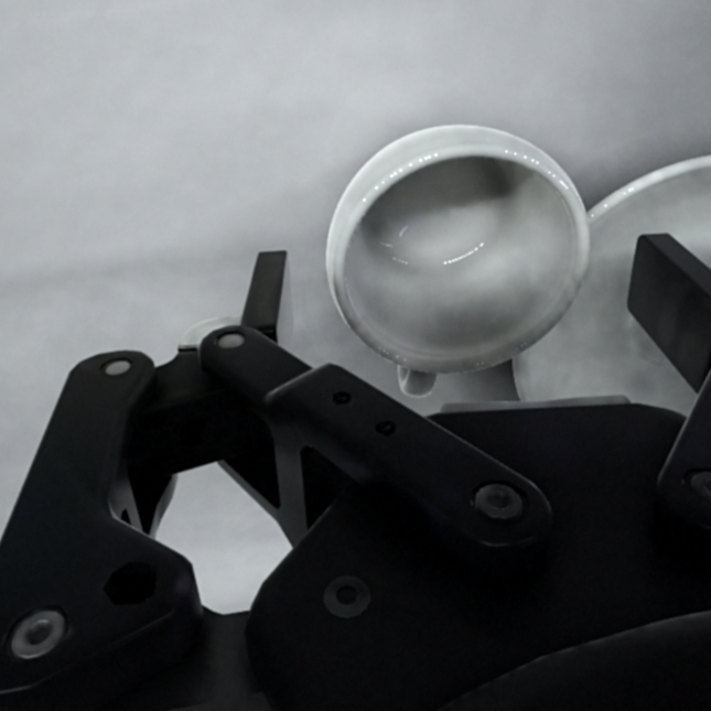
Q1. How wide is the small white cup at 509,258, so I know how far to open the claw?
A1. approx. 6.2 cm

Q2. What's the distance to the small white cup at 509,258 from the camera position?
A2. approx. 18.9 cm

